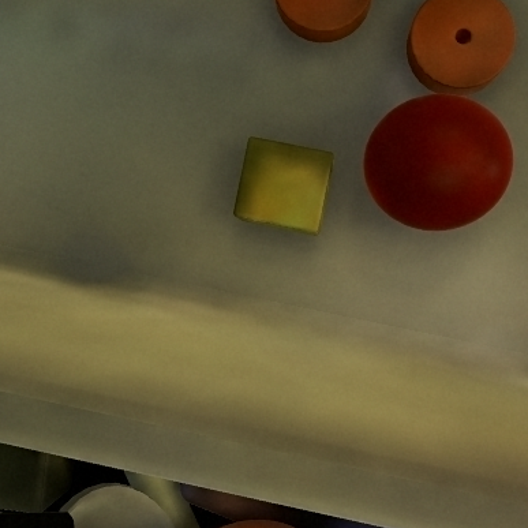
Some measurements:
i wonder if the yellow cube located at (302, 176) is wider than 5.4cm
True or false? False.
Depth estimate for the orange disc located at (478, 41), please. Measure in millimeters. 187mm.
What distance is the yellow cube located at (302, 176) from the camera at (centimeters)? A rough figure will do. 18cm.
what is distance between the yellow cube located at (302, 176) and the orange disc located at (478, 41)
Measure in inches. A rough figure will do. 3in.
